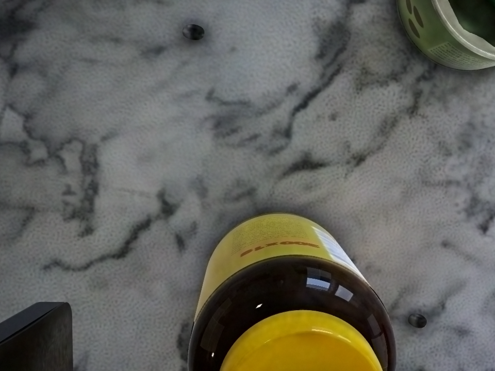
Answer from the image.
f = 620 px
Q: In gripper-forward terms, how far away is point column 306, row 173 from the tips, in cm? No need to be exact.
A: 22 centimetres
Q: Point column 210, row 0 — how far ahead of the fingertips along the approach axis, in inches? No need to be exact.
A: 8 inches
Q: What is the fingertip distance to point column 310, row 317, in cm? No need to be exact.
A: 7 centimetres
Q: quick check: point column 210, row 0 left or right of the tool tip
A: left
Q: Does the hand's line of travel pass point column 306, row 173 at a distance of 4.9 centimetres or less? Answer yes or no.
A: yes
